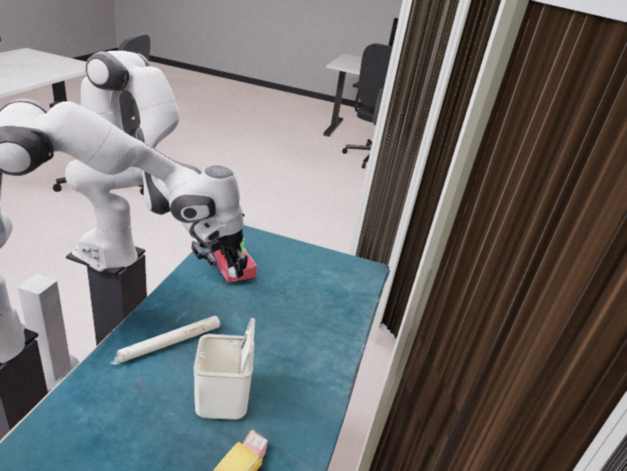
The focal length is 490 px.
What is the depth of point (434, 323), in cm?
134.8
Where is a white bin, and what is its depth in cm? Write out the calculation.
Pixel: (220, 360)
Edge pixels: (221, 418), (224, 335)
Size in the image = sqrt((224 - 221)^2 + (418 - 335)^2) = 83 px
Physical size ≈ 20.6 cm
Depth = focal length * physical size / size in the image = 490 * 20.6 / 83 = 121.6 cm
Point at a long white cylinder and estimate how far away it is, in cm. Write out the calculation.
Pixel: (136, 352)
Edge pixels: (114, 358), (219, 320)
Size in the image = sqrt((219 - 114)^2 + (358 - 320)^2) = 112 px
Physical size ≈ 31.2 cm
Depth = focal length * physical size / size in the image = 490 * 31.2 / 112 = 136.5 cm
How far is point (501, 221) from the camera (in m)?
1.08
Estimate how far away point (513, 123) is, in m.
1.03
